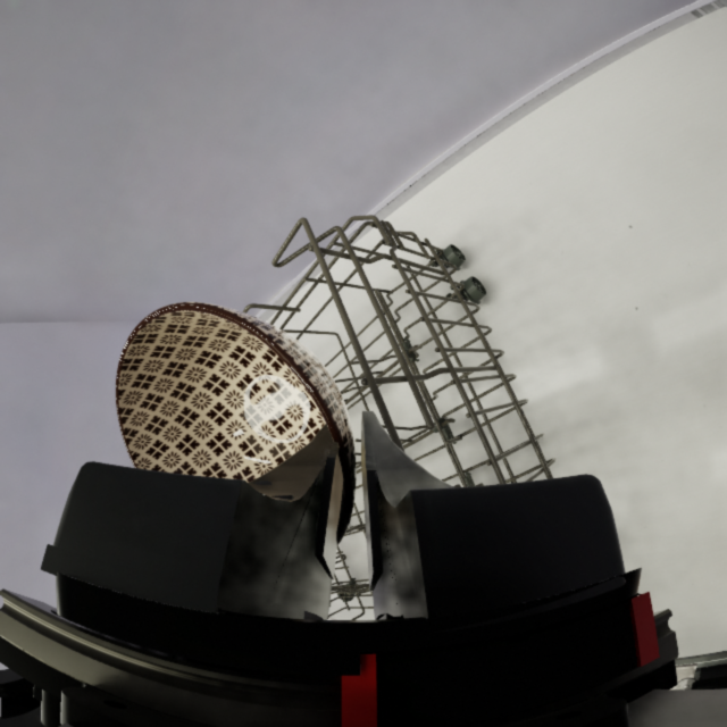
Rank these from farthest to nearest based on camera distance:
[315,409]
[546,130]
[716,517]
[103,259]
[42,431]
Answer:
1. [42,431]
2. [103,259]
3. [546,130]
4. [716,517]
5. [315,409]

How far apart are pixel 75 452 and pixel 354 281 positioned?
627 mm

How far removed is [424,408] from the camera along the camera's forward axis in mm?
241

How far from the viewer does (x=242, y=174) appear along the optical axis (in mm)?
408

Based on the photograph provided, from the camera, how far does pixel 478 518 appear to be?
0.092 feet

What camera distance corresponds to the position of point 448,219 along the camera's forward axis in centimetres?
45.8

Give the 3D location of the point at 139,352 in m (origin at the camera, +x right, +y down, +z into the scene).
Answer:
(-0.095, -0.005, 0.135)

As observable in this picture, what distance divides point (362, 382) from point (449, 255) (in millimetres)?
261

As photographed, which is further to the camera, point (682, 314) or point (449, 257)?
point (449, 257)

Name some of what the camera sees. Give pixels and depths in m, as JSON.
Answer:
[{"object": "grey metal dish rack", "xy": [409, 353], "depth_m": 0.455}]

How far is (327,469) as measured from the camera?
9.0 centimetres

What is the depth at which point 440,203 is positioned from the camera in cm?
46.5

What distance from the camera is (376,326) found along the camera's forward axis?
561mm

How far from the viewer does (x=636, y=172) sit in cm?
27.3

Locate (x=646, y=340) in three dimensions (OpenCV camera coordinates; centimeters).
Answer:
(28.4, -2.3, 28.8)

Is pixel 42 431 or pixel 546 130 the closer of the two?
pixel 546 130

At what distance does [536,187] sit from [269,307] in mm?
357

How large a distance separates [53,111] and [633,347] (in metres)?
0.633
